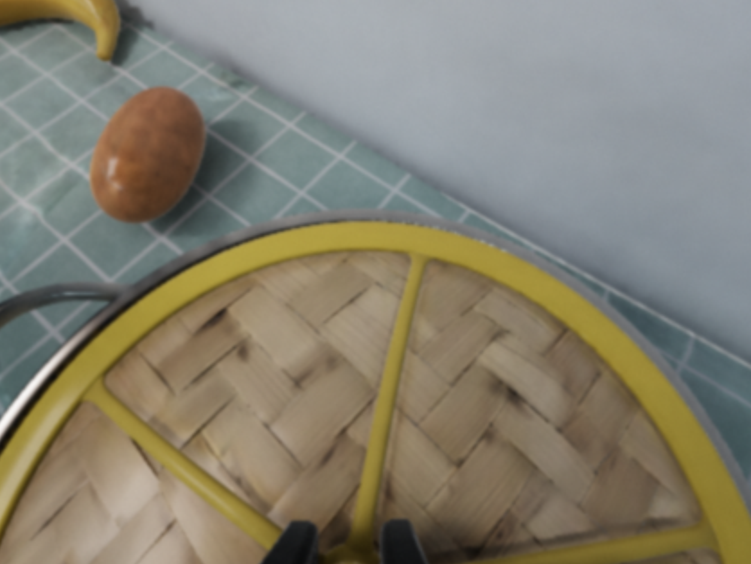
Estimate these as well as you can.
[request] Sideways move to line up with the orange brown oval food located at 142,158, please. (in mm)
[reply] Probably 128 mm left.
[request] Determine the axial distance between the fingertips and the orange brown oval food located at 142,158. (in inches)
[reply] Roughly 6.3 in ahead of the tips.
